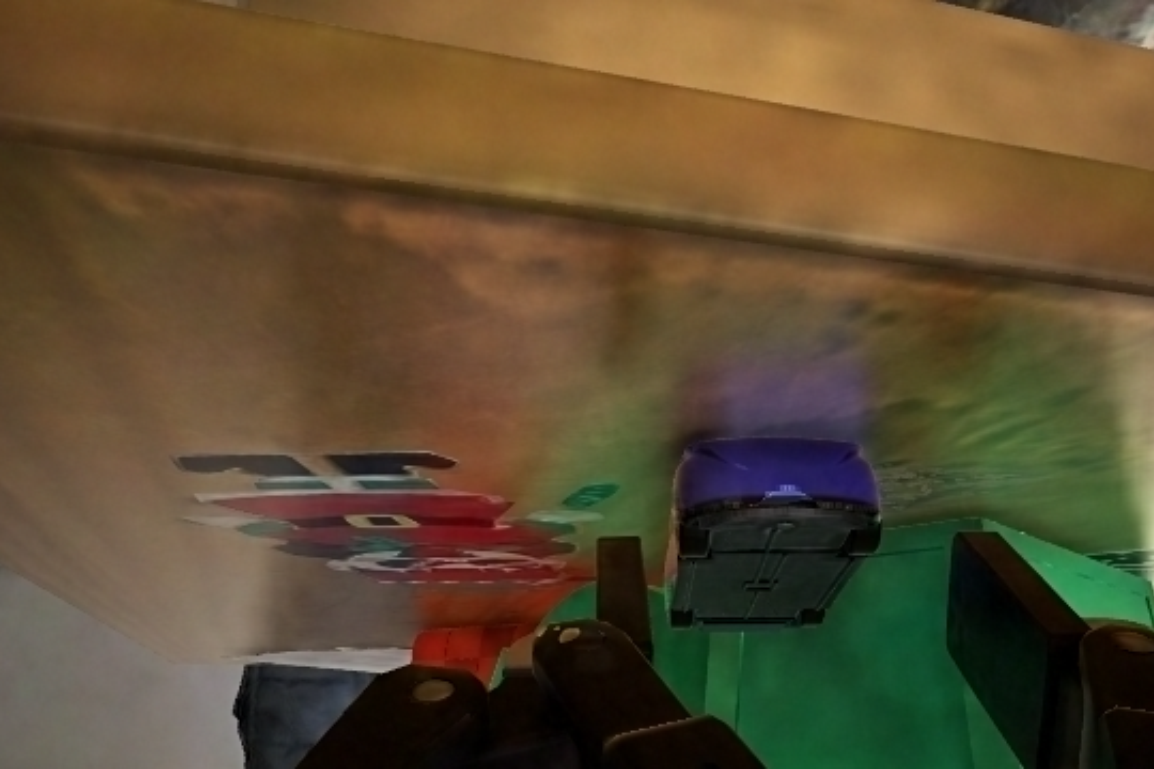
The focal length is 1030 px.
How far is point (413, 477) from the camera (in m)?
0.186
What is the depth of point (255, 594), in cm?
33.1
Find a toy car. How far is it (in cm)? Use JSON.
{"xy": [753, 573], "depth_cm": 17.6}
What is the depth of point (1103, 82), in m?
0.189
